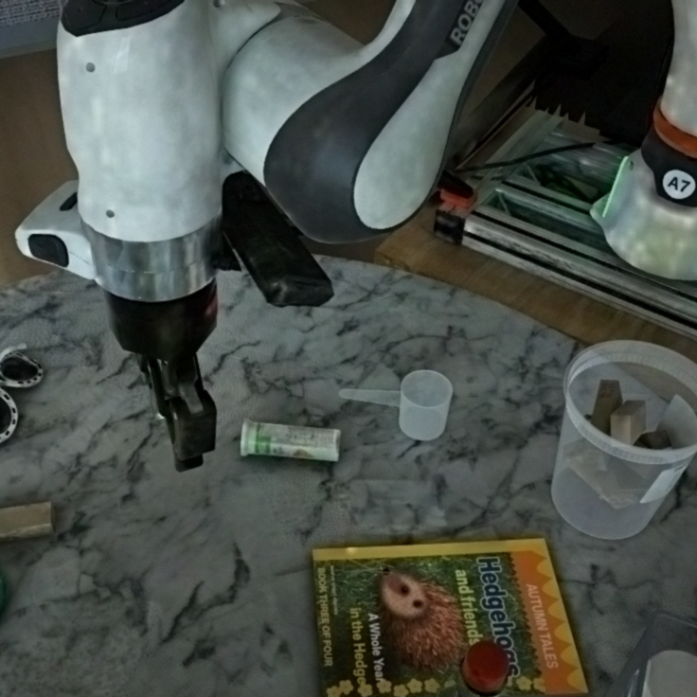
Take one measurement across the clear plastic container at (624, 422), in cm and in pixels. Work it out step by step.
Real size ≈ 16.2 cm
Edge pixels: (557, 509), (678, 353)
Size in pixels = √((678 − 557)² + (509 − 353)²) = 197 px
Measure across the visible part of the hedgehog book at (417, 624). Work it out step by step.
Real size ≈ 19.2 cm
Edge pixels: (318, 629), (567, 617)
Size in pixels = √((567 − 318)² + (629 − 617)²) = 249 px
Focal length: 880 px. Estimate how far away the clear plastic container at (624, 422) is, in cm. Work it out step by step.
Depth = focal length × real size / size in pixels = 880 × 16.2 / 197 = 72.4 cm
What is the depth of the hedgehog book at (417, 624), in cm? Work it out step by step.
Depth = focal length × real size / size in pixels = 880 × 19.2 / 249 = 67.9 cm
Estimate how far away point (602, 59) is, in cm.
133.1
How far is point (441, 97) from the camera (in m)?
0.45
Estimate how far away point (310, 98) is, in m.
0.45
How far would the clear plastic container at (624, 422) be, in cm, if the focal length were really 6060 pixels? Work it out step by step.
Depth = focal length × real size / size in pixels = 6060 × 16.2 / 197 = 498.3 cm
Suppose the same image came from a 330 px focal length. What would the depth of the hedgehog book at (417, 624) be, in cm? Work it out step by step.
Depth = focal length × real size / size in pixels = 330 × 19.2 / 249 = 25.4 cm
